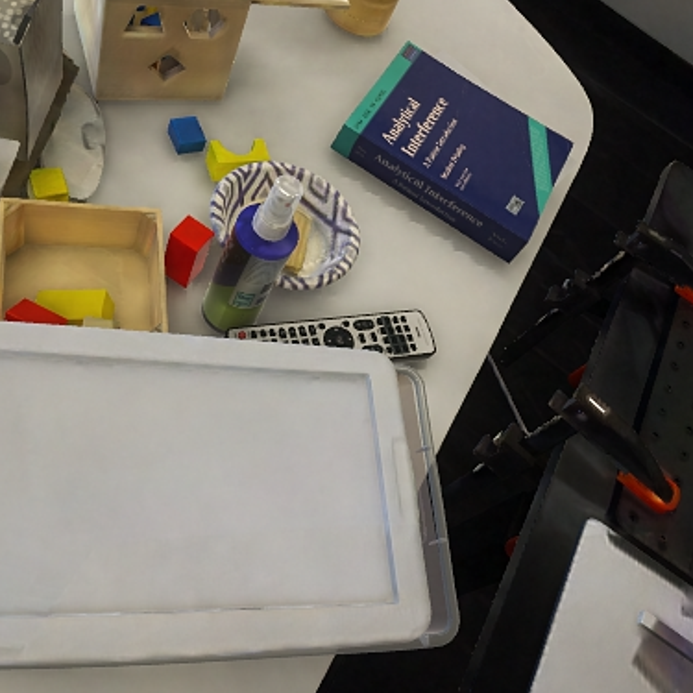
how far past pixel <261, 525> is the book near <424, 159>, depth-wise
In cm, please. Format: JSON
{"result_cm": 32.7}
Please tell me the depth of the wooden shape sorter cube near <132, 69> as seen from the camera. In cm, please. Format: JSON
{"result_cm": 71.8}
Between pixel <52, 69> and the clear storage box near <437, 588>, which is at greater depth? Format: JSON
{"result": "pixel <52, 69>"}
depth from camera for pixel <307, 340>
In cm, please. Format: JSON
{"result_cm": 67.0}
